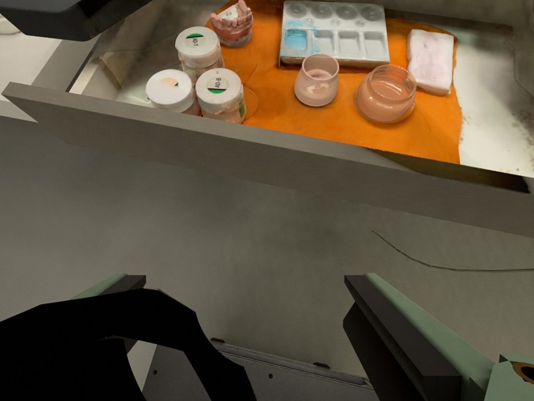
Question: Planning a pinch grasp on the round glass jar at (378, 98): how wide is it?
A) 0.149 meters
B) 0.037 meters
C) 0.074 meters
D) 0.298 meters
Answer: C

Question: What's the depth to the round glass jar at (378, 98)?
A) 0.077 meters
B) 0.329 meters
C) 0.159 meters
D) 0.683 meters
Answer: B

